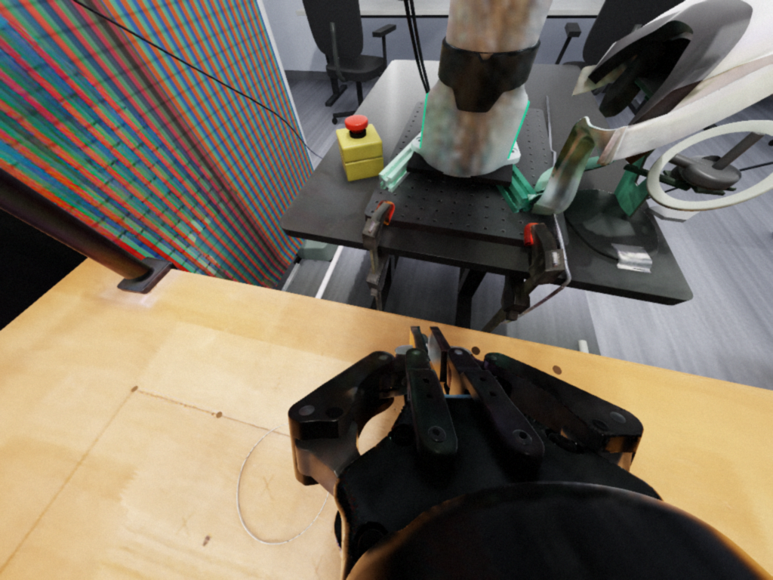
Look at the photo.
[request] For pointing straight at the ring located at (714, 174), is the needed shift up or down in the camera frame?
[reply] Up.
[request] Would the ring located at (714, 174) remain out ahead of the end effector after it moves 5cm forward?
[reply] Yes.
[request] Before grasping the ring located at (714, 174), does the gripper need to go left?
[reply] No.
